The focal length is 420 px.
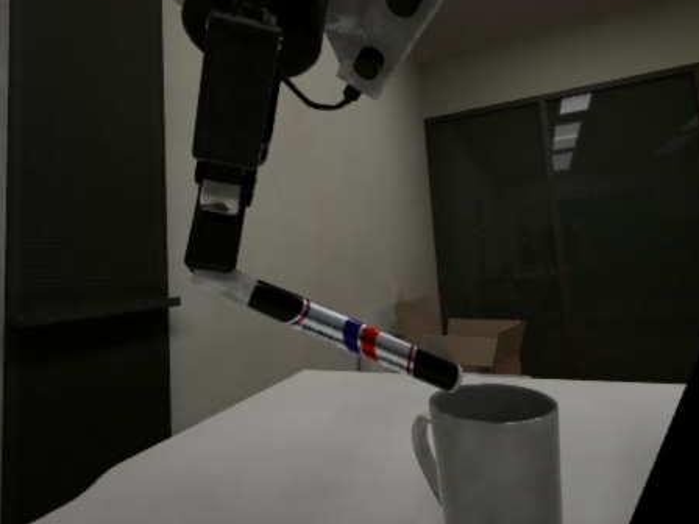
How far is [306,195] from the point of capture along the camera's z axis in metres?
1.577

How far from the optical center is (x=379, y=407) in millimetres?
689

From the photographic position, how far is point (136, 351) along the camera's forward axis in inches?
35.51

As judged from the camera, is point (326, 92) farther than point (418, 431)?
Yes

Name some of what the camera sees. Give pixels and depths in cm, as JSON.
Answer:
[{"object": "white mug", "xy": [506, 431], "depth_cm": 25.5}]

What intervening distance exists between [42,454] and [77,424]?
0.062m

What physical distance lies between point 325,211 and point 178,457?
4.070 feet

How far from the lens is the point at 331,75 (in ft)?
6.039

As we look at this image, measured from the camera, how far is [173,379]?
99.3 centimetres

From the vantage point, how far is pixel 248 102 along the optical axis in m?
0.166

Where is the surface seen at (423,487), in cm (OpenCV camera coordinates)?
(7.5, 22.3, 44.4)

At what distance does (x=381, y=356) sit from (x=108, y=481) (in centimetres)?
45.7

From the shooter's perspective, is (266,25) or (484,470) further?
(484,470)

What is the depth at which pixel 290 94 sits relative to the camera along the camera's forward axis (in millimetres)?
1515

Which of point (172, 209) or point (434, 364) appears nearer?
point (434, 364)

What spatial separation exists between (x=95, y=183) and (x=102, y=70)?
0.237m

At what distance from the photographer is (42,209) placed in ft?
2.434

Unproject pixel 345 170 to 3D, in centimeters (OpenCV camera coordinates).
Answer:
(-1.5, -42.8, 191.2)
